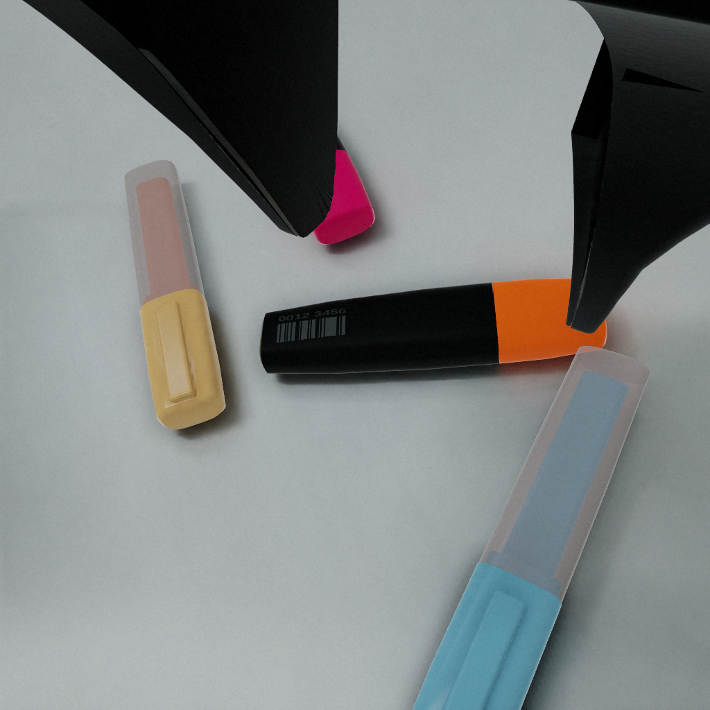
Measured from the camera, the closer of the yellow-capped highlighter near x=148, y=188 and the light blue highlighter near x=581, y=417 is the light blue highlighter.
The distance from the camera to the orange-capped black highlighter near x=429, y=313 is 22.2 cm.
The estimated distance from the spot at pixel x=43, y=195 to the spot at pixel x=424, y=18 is 18.2 cm.
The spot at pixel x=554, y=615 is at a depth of 17.4 cm.
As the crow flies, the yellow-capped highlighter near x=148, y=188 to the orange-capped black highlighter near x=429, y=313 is 12.5 cm.
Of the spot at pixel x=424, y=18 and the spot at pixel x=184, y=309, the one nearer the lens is the spot at pixel x=184, y=309.
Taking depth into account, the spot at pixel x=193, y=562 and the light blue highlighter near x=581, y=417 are 11.6 cm apart.
